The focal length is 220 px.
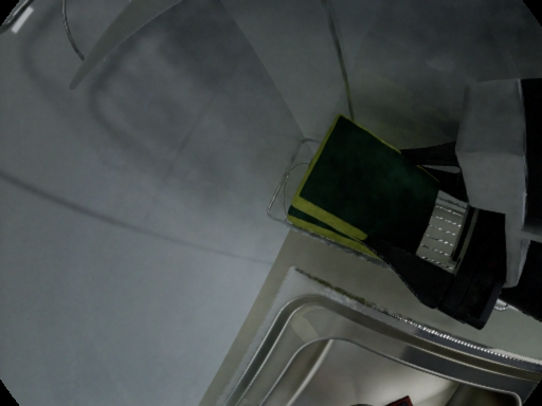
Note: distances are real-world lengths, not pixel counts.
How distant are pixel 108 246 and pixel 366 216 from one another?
15.4cm

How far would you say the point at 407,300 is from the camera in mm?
202

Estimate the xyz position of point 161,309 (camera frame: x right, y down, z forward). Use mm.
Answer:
(-87, 84, 148)

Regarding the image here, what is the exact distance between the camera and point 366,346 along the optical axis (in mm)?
211

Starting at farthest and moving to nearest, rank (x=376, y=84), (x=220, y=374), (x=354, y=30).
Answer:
1. (x=220, y=374)
2. (x=376, y=84)
3. (x=354, y=30)

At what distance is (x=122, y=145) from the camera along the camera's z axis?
9.4 cm

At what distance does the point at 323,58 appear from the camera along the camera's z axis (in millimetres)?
123

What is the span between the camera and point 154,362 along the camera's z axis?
0.15m

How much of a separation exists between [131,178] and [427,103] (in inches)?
7.29

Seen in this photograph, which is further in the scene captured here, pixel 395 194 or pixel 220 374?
pixel 220 374

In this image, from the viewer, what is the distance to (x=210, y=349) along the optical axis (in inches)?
8.87

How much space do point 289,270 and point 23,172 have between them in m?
0.27

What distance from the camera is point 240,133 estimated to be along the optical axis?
16.4 centimetres

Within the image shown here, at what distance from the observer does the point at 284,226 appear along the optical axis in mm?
276

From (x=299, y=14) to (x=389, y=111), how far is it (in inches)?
3.68

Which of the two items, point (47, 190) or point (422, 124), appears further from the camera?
point (422, 124)

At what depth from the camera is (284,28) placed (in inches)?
4.33

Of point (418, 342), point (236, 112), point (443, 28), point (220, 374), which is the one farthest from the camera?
point (220, 374)

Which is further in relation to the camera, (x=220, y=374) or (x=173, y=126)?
(x=220, y=374)

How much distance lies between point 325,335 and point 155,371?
20.0 cm

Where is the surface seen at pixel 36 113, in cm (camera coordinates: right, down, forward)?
(-10.0, -3.8, 5.1)

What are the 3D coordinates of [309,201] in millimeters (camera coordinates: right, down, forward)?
(23, -1, 129)

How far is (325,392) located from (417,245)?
0.45 meters
